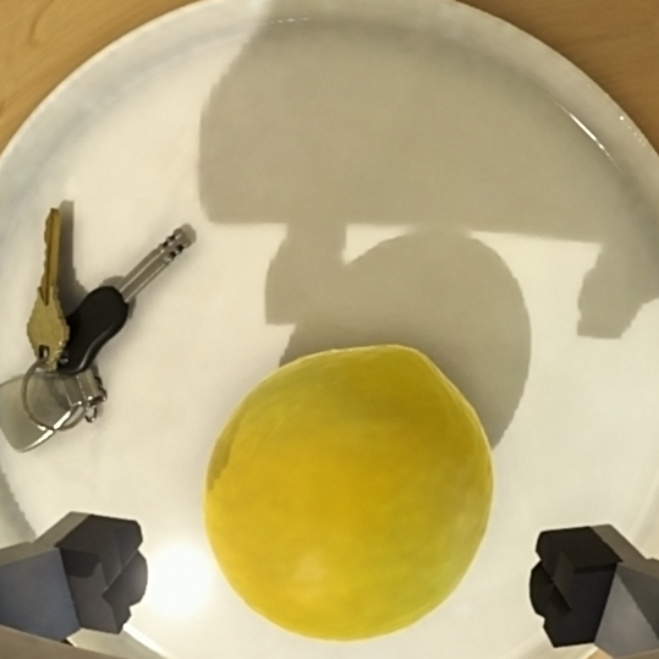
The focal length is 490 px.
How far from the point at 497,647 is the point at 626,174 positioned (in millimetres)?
172

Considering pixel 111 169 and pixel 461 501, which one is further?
pixel 111 169

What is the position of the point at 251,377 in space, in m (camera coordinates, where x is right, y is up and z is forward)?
(-0.023, -0.014, 0.145)

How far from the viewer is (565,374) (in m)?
0.138

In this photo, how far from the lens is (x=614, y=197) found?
0.132 metres

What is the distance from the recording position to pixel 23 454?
0.154 m

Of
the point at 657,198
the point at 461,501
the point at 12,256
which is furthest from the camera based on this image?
the point at 12,256

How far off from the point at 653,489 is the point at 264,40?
0.644 ft

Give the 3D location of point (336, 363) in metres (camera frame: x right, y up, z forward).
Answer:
(0.002, -0.007, 0.101)

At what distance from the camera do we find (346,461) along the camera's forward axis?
87mm

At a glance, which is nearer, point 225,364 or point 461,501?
point 461,501

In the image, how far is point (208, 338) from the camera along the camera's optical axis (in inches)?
5.70

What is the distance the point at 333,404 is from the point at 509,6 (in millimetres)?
145

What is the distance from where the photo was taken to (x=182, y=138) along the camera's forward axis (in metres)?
0.140

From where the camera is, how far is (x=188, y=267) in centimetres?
14.3

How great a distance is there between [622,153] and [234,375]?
13.7 centimetres

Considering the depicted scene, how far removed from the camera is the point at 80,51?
146 millimetres
